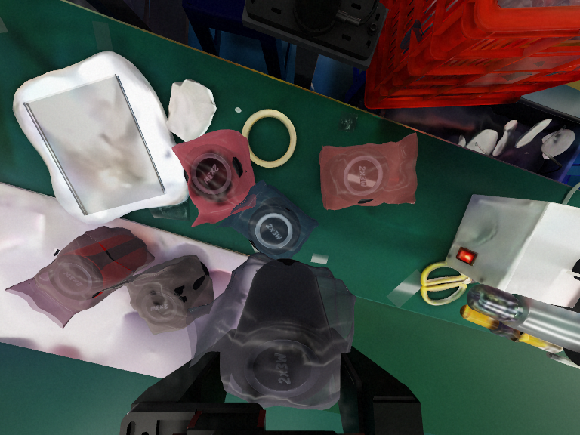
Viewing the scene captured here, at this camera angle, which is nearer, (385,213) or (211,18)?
(385,213)

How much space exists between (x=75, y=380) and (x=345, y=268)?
71.4cm

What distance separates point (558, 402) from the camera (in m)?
0.494

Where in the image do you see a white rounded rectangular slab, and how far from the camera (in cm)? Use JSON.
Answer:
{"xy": [80, 124], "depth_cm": 30.0}

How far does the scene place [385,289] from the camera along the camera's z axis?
407 mm

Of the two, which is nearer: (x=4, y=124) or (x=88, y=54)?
(x=88, y=54)

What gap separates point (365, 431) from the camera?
0.092 metres

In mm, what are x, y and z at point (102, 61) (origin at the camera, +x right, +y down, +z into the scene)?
(-296, -246, 288)

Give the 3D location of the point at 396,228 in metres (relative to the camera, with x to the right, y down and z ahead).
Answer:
(0.218, 0.023, 0.375)

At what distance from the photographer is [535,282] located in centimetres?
28.3

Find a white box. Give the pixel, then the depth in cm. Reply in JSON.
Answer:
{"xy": [518, 285], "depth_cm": 28.3}

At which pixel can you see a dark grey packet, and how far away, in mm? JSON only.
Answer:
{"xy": [268, 343], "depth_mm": 117}

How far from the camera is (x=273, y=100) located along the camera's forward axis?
1.047 feet

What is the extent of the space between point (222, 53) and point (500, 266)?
131.7cm

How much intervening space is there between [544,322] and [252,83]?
431 millimetres

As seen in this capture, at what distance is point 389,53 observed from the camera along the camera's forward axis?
0.464 m

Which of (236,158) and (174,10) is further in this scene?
(174,10)

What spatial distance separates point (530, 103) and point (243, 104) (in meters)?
1.042

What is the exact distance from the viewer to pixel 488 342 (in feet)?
1.461

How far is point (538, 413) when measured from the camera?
1.649ft
